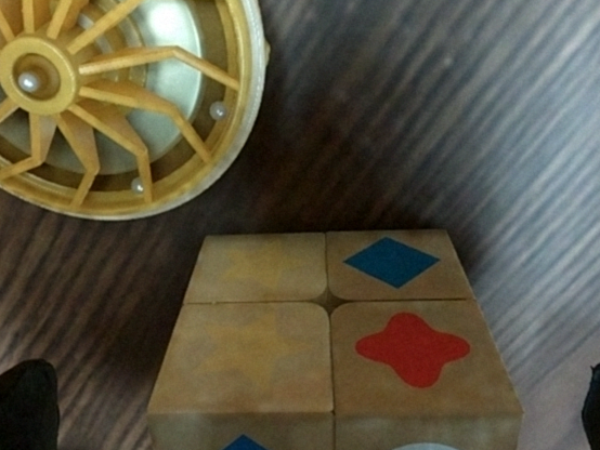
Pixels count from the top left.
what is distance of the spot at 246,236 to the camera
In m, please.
Approx. 0.116 metres.

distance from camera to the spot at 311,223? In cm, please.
Approx. 11.6 centimetres.

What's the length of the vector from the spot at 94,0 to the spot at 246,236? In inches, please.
Approx. 2.1 inches.

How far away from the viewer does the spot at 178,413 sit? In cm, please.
Approx. 7.4 centimetres.

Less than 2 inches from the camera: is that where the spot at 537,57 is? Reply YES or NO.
NO.

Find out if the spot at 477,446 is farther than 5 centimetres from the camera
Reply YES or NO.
YES.

